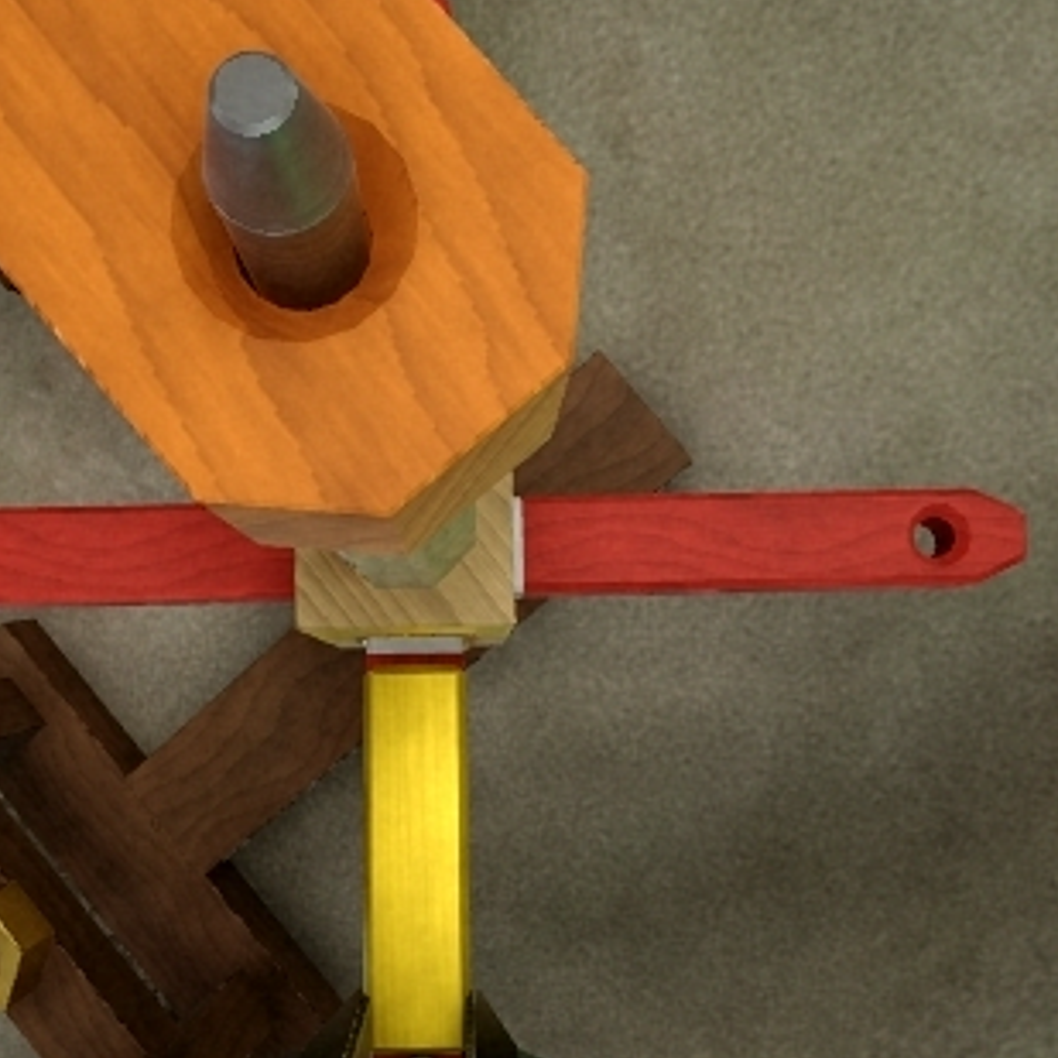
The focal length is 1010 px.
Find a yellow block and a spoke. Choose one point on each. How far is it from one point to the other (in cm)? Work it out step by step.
Yellow block: at (409, 1022), depth ≈ 16.9 cm
Spoke: at (580, 542), depth ≈ 18.7 cm
Gap in the image plane ≈ 8.7 cm
Depth gap = 18.7 - 16.9 = 1.8 cm
Straight-line distance = sqrt(gap in the image plane^2 + depth gap^2) = sqrt(8.7^2 + 1.8^2) = 8.9 cm
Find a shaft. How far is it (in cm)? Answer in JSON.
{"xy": [258, 104], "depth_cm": 4.7}
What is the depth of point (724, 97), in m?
0.252
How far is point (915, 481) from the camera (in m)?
0.252
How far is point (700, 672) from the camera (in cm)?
26.9
